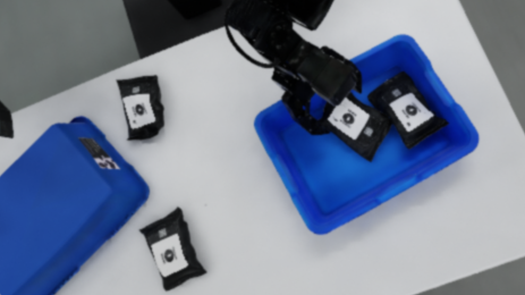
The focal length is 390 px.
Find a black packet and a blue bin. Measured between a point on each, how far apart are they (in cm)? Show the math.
Black packet: pixel (174, 230), depth ≈ 71.6 cm
Blue bin: pixel (54, 203), depth ≈ 70.1 cm
Difference in the image plane ≈ 21.5 cm
Depth difference = 71.6 - 70.1 = 1.5 cm
Distance = √(difference in the image plane² + depth difference²) = √(21.5² + 1.5²) = 21.6 cm
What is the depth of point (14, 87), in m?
1.752
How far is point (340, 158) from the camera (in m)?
0.731
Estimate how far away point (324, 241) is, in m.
0.710
